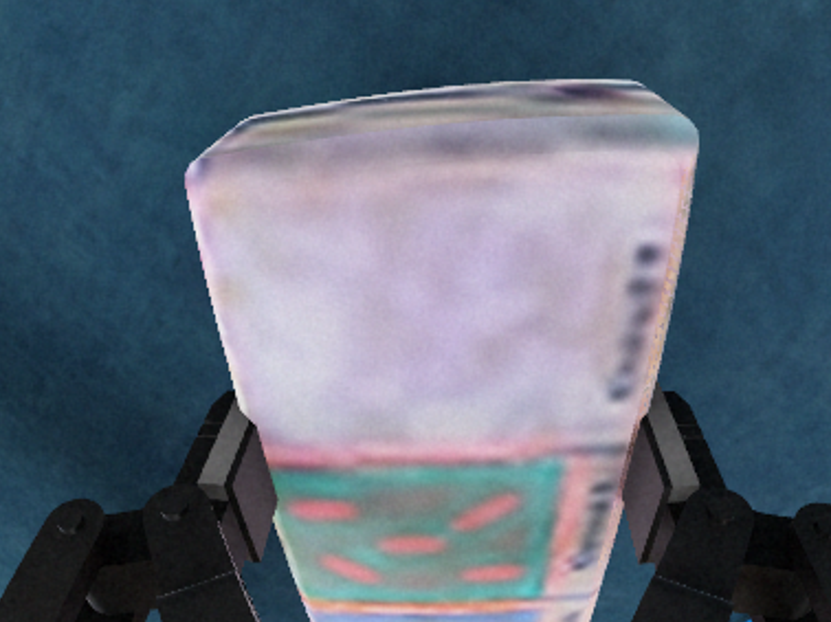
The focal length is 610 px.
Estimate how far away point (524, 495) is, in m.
0.116
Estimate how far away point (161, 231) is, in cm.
20.0
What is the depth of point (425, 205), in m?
0.085
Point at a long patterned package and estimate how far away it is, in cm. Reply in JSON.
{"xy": [493, 280], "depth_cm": 9.2}
